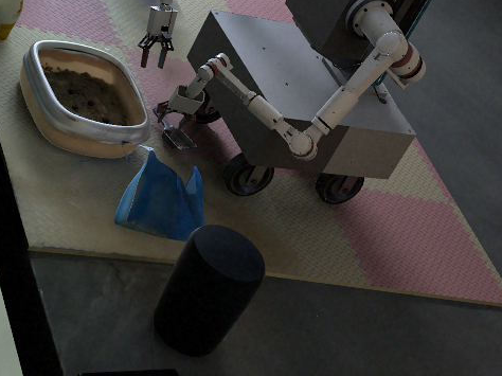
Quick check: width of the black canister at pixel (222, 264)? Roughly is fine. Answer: 0.2 meters
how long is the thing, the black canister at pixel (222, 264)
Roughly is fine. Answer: 0.4 meters
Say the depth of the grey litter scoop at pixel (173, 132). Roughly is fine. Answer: 4.7 meters
